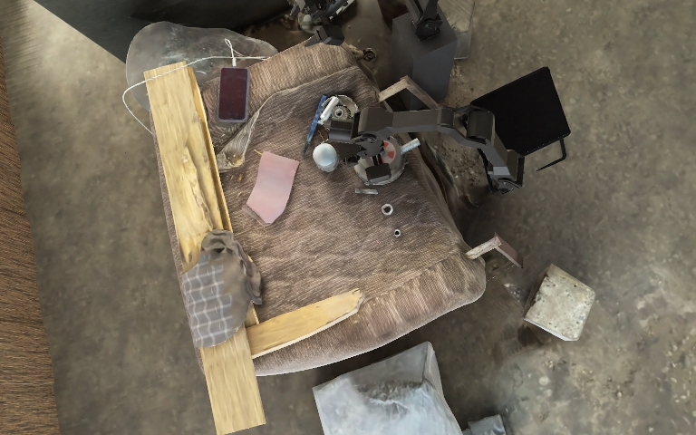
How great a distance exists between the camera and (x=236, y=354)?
1798 millimetres

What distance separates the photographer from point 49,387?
242.9 centimetres

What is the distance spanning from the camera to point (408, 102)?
2.393 m

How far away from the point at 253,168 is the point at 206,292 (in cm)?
38.6

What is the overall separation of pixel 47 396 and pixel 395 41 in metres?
1.616

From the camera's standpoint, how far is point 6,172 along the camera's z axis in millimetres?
2555

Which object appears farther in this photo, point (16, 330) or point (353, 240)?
point (16, 330)

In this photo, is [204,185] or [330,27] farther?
[204,185]

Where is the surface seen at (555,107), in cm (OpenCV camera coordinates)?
(62.9, -33.4, 220.0)

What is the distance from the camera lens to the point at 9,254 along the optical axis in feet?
7.904

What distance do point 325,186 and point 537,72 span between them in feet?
2.562

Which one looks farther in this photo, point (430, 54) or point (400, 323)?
point (430, 54)

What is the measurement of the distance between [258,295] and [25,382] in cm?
93.2

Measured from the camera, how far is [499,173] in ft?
5.952

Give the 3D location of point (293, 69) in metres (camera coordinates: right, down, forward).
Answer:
(-0.153, -0.412, 2.016)

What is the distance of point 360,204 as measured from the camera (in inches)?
77.46

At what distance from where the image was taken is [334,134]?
1742mm
